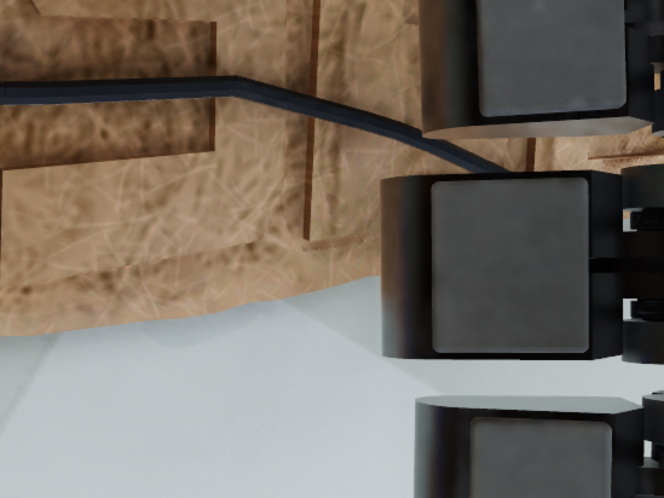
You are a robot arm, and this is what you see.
Prompt: Quick one: depth of the spot at pixel (109, 220)?
Response: Approximately 15.0 centimeters

Prompt: If you stretched a string from the spot at pixel (396, 167) straight to the spot at pixel (51, 363), how long would it be?
Response: Approximately 7.6 centimeters

Prompt: how far away is the spot at pixel (149, 163) from the camera in this shot
Response: Approximately 15.2 centimeters

Prompt: What's the distance between the spot at pixel (278, 314) and the spot at pixel (646, 179)?
Response: Approximately 7.6 centimeters

